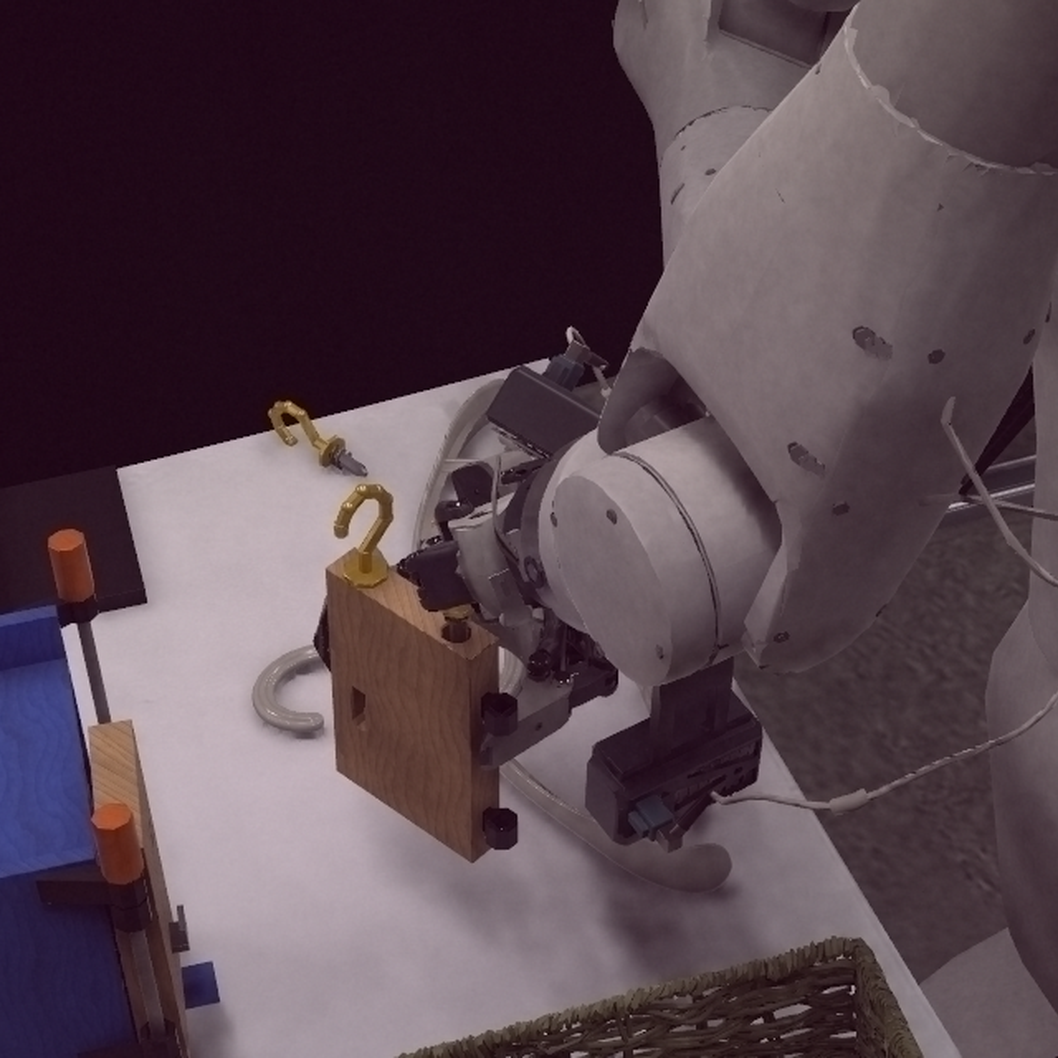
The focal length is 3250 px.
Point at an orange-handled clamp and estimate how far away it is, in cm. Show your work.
Pixel: (111, 850)
Edges: (108, 803), (126, 884)
Size in pixels = sqrt((126 - 108)^2 + (884 - 803)^2) = 83 px
True size ≈ 3.2 cm
Distance from the camera = focal length * true size / size in pixels = 3250 * 3.2 / 83 = 125.3 cm
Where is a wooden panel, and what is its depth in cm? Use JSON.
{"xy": [432, 726], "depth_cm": 137.3}
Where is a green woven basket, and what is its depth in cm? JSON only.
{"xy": [891, 1040], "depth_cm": 121.8}
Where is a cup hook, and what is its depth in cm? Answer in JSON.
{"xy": [366, 566], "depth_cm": 135.8}
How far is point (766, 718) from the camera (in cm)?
258.8
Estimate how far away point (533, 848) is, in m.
1.504
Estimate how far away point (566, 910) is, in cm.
146.8
